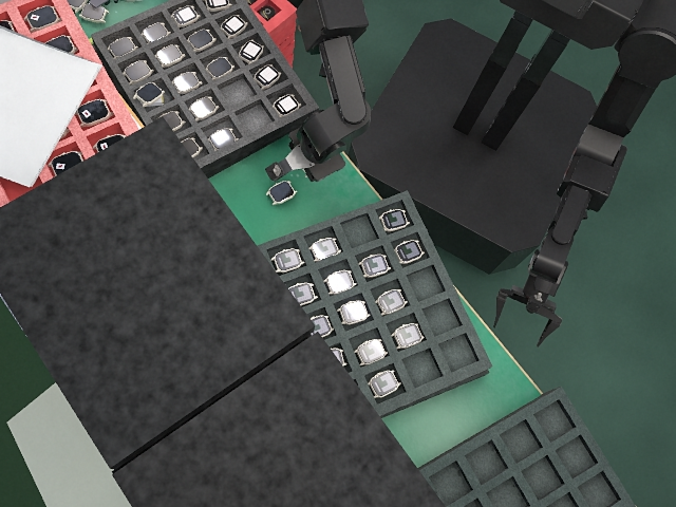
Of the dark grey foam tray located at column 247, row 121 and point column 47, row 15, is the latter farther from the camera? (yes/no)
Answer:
no
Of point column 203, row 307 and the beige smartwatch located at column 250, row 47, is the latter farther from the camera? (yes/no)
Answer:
yes
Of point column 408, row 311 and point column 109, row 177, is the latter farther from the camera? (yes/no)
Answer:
no
